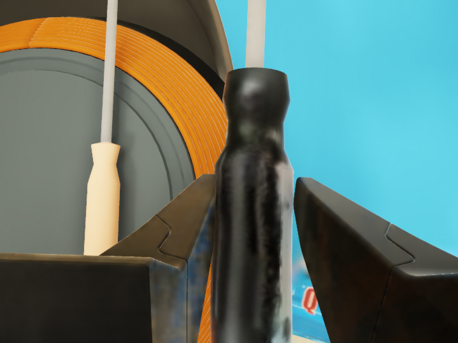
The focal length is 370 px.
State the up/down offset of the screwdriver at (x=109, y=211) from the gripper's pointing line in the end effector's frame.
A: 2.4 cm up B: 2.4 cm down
B
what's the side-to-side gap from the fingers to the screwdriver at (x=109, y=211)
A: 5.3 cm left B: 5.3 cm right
A
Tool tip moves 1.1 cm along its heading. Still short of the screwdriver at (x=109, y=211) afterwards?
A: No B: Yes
B
